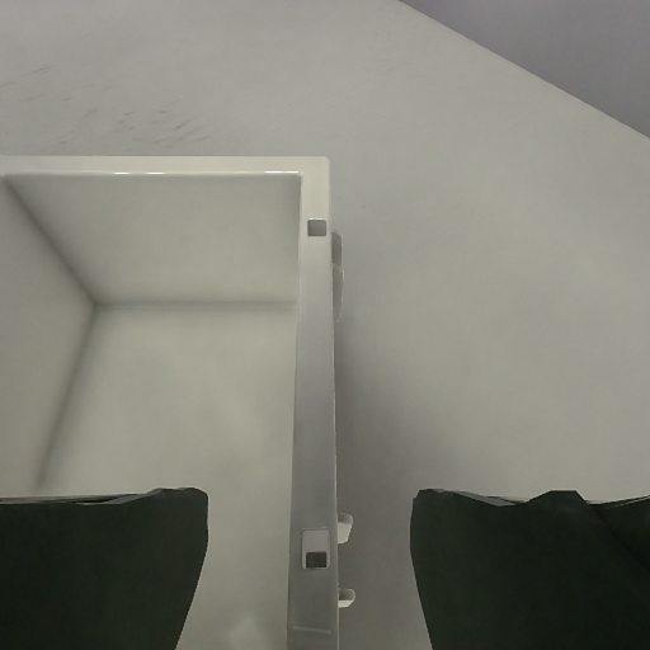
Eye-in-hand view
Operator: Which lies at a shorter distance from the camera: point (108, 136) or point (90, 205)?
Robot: point (90, 205)
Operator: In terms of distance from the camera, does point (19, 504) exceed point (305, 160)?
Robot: no
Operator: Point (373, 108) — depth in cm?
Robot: 30.9 centimetres
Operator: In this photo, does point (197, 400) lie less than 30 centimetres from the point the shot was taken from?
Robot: yes
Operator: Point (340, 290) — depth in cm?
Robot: 15.4 centimetres
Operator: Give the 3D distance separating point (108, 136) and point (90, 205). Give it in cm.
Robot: 15.5 centimetres
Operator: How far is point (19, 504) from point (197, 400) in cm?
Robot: 15.7 centimetres
